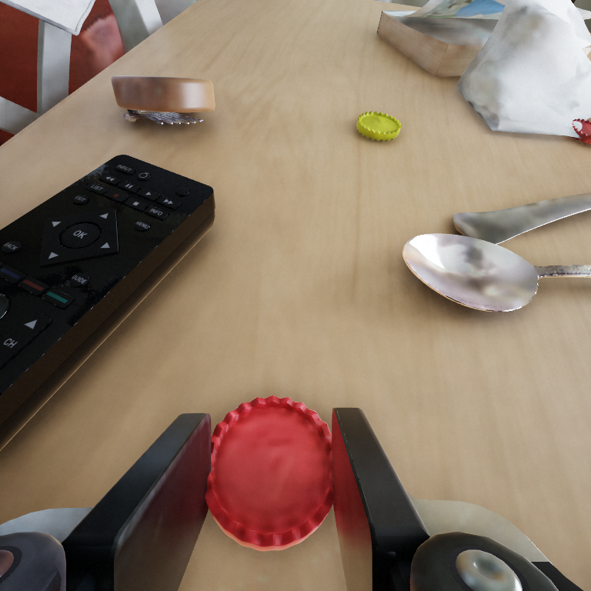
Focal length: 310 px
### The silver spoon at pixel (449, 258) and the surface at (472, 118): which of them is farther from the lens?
Farther: the surface at (472, 118)

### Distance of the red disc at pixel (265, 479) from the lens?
Roughly 0.070 meters.

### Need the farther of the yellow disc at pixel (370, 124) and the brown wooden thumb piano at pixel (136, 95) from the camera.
The yellow disc is the farther one.

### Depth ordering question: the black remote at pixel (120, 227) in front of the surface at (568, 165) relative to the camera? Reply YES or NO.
YES.

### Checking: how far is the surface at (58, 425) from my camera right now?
Depth: 0.102 meters.

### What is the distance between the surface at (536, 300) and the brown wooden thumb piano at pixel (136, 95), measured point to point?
~0.246 meters

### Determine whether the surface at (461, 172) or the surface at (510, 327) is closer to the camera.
I'd say the surface at (510, 327).

